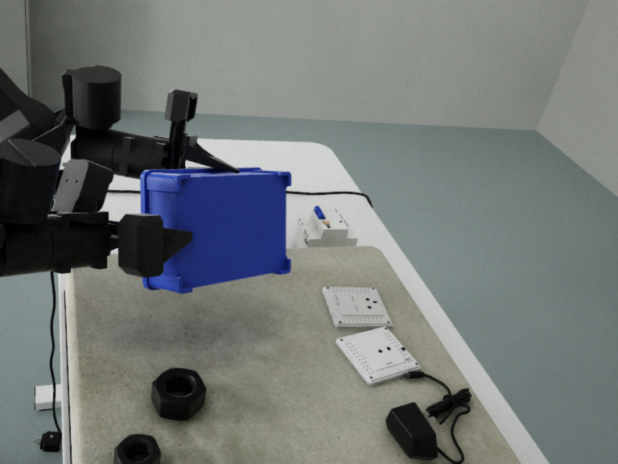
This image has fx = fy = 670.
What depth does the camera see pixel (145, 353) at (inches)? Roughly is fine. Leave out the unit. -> 32
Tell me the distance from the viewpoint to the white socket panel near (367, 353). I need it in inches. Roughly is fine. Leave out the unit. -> 35
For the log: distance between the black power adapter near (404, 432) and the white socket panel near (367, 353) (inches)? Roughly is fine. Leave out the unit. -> 6
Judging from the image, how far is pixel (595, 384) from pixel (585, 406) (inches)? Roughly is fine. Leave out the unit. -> 5
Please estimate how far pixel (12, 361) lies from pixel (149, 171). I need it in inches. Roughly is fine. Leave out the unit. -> 46
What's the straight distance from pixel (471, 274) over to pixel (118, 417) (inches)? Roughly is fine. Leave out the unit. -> 76
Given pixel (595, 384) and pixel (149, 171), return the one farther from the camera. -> pixel (595, 384)
